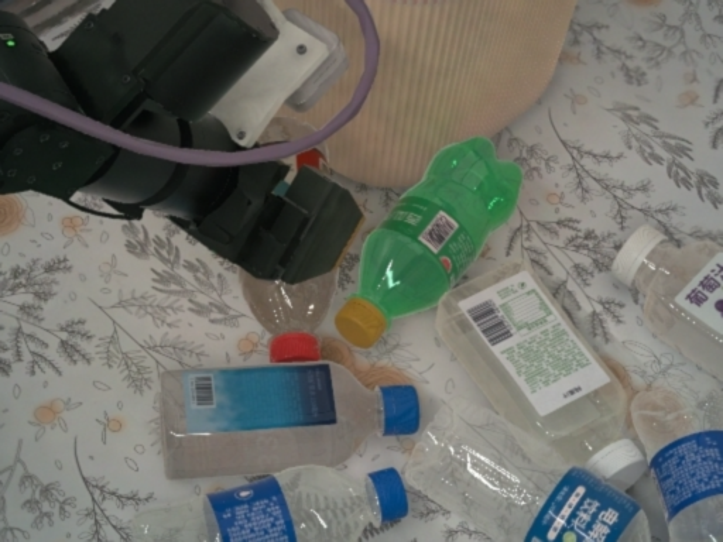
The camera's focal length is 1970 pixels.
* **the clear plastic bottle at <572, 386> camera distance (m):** 1.18
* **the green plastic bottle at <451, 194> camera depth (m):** 1.23
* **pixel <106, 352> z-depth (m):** 1.22
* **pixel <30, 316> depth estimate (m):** 1.23
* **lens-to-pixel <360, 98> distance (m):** 0.90
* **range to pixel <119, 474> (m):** 1.17
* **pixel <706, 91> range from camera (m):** 1.37
